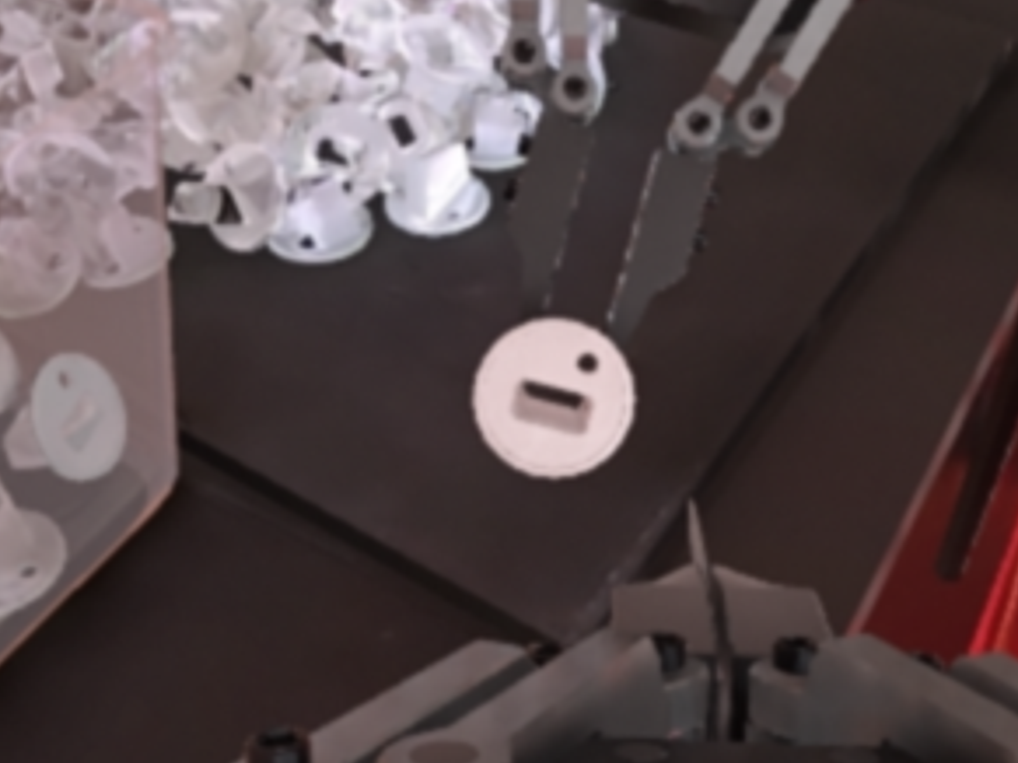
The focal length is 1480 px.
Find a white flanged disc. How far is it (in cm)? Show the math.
Position in the image: (348, 229)
Opposite edges: (320, 172), (320, 262)
Span in the image = 262 - 172 = 90 px
True span ~ 2.9 cm
Depth = focal length * true span / span in the image = 1480 * 2.9 / 90 = 47.7 cm
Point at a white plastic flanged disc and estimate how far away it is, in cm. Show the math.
Position in the image: (550, 453)
Opposite edges: (476, 397), (632, 397)
Span in the image = 632 - 476 = 156 px
True span ~ 3.3 cm
Depth = focal length * true span / span in the image = 1480 * 3.3 / 156 = 31.3 cm
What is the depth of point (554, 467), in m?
0.315
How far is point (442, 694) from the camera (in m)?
0.135
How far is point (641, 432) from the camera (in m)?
0.412
